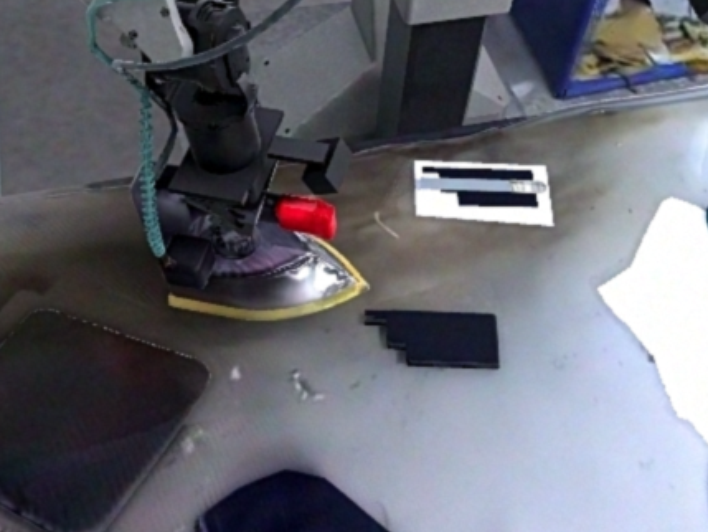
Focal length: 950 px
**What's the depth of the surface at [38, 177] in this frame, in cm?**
209.0

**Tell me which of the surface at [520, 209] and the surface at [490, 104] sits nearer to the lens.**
surface at [520, 209]

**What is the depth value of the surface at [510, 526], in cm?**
88.3

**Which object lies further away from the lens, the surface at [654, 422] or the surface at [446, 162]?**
surface at [446, 162]

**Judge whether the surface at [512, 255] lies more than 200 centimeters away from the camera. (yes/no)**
No

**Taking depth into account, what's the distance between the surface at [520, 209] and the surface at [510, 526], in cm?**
37.1

